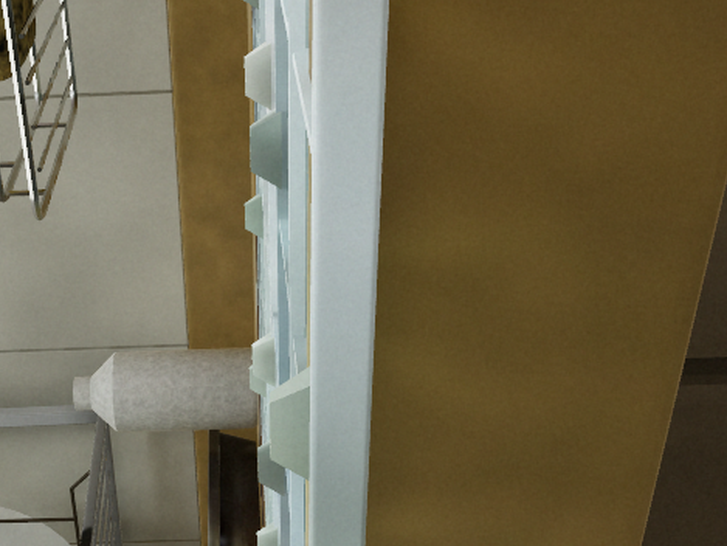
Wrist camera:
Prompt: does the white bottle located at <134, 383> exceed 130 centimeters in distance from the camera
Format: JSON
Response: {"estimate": false}

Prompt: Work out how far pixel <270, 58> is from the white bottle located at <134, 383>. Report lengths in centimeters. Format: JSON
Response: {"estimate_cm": 54.8}

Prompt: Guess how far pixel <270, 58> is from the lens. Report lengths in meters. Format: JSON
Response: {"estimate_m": 0.209}

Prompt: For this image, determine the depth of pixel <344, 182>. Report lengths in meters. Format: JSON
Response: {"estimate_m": 0.088}

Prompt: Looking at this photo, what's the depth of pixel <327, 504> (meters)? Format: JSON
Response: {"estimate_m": 0.103}

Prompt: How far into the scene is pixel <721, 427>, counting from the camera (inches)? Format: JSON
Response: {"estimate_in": 7.3}

